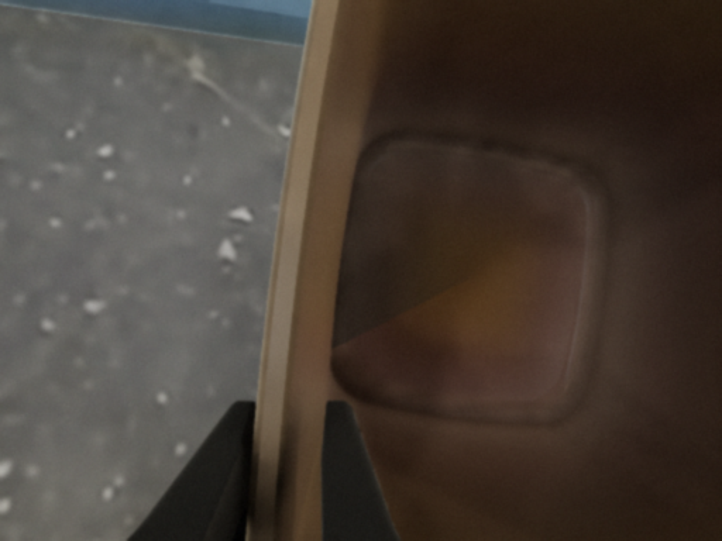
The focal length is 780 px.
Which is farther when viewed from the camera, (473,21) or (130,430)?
(130,430)

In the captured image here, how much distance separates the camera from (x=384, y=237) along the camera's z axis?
36.8 cm

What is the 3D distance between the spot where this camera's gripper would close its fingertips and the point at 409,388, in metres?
0.256

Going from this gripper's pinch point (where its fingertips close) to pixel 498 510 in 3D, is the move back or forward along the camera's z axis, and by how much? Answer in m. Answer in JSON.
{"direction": "forward", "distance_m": 0.130}

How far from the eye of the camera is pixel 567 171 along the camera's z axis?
14.99 inches

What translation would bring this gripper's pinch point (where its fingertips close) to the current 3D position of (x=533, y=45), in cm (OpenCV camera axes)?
(6.8, -9.9, 14.4)

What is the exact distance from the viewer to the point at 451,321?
14.67 inches

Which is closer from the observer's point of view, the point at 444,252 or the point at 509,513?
the point at 509,513

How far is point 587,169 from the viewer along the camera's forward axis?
37.7 centimetres

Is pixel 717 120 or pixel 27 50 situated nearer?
pixel 717 120

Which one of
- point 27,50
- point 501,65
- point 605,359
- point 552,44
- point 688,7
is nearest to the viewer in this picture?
point 688,7

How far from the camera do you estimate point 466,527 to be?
227 millimetres

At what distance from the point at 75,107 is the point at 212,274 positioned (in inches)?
4.35

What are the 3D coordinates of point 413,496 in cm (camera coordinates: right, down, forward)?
(1.6, 7.0, 24.2)

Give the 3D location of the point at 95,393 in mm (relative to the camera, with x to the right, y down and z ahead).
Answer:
(-116, 54, 340)

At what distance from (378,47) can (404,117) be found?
13.2 centimetres

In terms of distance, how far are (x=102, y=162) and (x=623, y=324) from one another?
0.263m

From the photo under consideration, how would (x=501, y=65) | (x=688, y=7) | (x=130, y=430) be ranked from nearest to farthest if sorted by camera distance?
(x=688, y=7) < (x=501, y=65) < (x=130, y=430)

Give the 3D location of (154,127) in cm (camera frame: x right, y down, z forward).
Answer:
(-10.9, -7.5, 41.1)

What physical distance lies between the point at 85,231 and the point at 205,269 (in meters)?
0.059

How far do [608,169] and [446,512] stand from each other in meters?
0.199

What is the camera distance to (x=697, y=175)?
314 millimetres

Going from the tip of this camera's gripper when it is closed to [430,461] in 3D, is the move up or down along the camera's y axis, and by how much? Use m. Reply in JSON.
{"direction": "down", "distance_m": 0.046}

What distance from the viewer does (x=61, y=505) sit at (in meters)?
0.315

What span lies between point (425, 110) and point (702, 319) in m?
0.140

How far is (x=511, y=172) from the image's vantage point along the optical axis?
0.378 metres

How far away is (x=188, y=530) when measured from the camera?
81 millimetres
